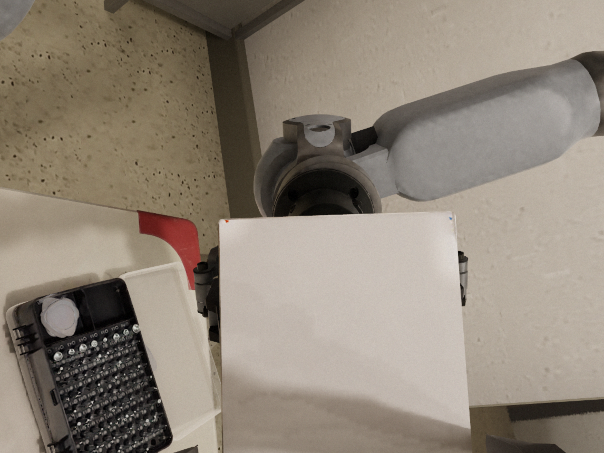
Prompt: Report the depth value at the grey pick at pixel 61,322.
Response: 49.3 cm.

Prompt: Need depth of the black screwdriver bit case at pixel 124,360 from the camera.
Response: 52.0 cm.

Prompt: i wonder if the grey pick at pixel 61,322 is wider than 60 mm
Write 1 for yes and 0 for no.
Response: 0

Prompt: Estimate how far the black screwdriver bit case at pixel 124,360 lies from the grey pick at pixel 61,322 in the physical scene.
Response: 6.3 cm.

